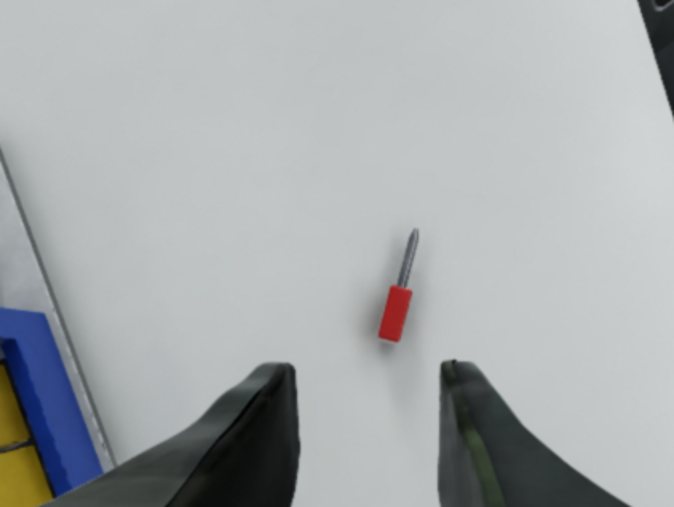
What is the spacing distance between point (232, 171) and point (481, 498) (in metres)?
0.181

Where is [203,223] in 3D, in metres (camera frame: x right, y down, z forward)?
(-0.046, -0.008, 0.221)

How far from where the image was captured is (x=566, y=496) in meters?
0.056

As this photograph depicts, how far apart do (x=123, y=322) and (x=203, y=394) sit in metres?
0.038

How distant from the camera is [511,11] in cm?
23.1

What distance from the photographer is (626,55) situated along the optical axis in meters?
0.226

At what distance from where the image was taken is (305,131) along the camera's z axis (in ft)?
0.740

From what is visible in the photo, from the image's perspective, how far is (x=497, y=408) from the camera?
81 millimetres

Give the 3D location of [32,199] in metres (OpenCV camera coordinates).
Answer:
(-0.104, -0.016, 0.225)

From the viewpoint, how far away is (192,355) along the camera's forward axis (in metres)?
0.212

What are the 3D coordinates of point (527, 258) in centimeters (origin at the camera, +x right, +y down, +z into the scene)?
(7.4, 0.3, 21.3)

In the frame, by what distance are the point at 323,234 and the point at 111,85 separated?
0.092 metres

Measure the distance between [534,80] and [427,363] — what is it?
115 millimetres

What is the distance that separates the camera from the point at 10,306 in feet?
0.688

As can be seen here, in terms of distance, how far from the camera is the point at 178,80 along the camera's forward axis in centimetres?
23.1

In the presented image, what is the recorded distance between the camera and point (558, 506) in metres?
0.054
